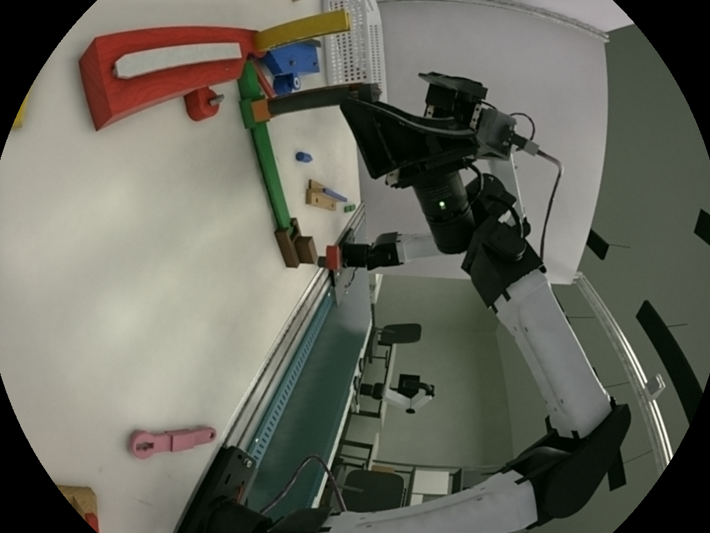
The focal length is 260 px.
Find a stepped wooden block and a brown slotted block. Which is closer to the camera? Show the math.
Stepped wooden block: pixel (315, 191), depth: about 42.9 cm
Brown slotted block: pixel (299, 252), depth: about 37.3 cm
Comparison: 37.3 < 42.9
Closer to the camera: brown slotted block
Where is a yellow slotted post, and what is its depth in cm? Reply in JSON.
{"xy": [279, 35], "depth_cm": 17.6}
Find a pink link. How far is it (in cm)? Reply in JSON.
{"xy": [200, 437], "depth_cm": 18.4}
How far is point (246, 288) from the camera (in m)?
0.289
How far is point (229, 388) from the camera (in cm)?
25.2
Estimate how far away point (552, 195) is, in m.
0.288
